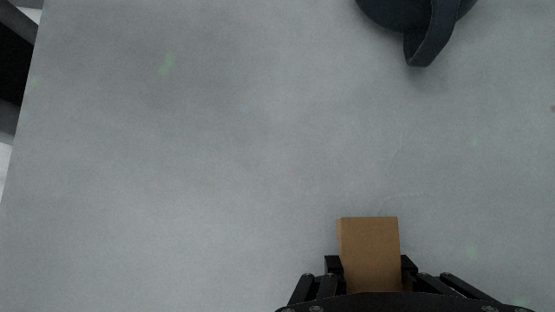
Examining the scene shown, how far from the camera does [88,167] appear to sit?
0.247 m

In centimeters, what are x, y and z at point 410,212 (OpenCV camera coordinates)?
(8.6, 3.7, 22.7)

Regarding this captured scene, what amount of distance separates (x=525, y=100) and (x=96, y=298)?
31.3 cm

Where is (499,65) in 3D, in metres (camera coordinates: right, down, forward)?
(0.154, -0.063, 0.244)

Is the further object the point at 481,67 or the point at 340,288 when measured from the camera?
the point at 481,67

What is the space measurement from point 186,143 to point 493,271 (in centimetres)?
21.4

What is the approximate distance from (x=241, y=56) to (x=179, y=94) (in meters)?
0.052

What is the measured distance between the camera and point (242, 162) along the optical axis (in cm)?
24.1

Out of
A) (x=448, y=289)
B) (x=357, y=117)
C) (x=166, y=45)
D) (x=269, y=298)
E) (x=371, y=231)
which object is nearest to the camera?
(x=448, y=289)

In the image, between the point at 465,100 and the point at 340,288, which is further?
the point at 465,100

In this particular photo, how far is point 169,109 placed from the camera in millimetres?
253

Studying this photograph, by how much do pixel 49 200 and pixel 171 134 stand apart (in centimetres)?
9.5

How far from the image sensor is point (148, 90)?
0.844 feet

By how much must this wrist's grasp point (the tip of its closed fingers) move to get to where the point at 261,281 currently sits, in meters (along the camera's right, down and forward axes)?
(-0.058, 0.017, 0.033)

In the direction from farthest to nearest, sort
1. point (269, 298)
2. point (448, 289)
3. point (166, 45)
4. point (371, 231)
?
point (166, 45) > point (269, 298) > point (371, 231) > point (448, 289)

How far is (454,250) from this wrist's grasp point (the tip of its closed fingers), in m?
0.070

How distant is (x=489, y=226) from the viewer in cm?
22.2

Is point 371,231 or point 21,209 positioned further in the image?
point 21,209

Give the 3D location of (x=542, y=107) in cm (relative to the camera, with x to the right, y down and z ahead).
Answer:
(17.7, -3.3, 23.6)

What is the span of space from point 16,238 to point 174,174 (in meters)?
0.116

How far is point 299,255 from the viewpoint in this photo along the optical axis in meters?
0.226

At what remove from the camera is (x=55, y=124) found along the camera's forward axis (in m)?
0.256

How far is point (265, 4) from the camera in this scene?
26.6 cm

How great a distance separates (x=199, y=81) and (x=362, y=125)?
121 mm

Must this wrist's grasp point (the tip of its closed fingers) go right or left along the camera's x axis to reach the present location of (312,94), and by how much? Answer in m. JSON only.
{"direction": "left", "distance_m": 0.023}

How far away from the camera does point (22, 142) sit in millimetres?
255

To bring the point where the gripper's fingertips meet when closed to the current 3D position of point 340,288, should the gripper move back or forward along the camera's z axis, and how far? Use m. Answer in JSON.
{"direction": "back", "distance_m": 0.028}
